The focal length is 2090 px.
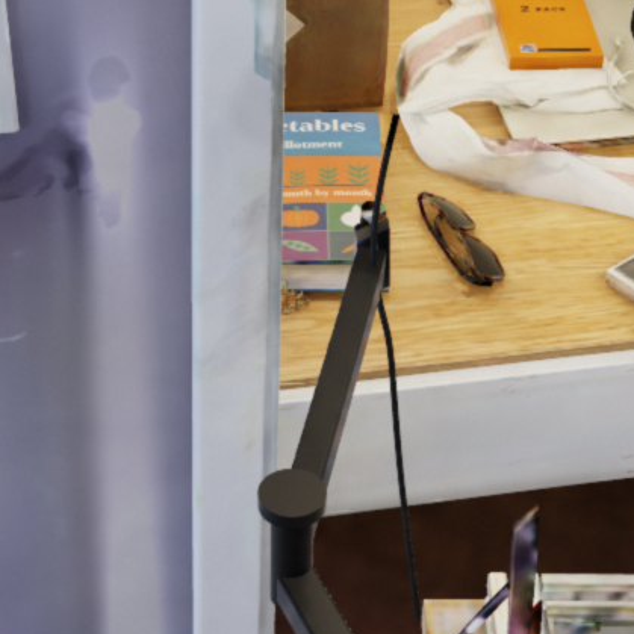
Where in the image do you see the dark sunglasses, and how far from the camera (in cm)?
(460, 220), 191.7 cm

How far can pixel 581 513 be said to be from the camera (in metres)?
2.69

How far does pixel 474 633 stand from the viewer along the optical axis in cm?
156.5

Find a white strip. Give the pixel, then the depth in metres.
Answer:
(422, 82), 2.051 metres

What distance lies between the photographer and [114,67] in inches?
54.93

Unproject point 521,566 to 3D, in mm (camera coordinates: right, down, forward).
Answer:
(142, 174, 1450)

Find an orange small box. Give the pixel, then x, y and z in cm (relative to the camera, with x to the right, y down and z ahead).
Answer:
(531, 37), at (21.9, -28.6, 212.6)

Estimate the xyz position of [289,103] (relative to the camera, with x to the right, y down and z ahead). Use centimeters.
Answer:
(-2.7, -21.1, 206.2)

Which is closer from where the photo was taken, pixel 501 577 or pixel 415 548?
pixel 501 577

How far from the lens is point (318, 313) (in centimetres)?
183.3

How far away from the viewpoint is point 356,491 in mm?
1841

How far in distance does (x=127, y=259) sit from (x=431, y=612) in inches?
13.98

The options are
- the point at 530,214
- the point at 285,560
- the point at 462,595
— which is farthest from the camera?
the point at 462,595

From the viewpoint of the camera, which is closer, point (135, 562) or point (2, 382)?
point (2, 382)

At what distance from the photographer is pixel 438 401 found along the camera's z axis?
1789 mm

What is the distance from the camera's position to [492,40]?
2152 millimetres

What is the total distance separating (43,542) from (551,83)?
29.09 inches

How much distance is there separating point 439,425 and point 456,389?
0.04 meters

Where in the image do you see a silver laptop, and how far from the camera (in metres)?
(615, 123), 2.044 metres

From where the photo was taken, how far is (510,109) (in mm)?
2055

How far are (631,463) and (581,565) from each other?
759 millimetres
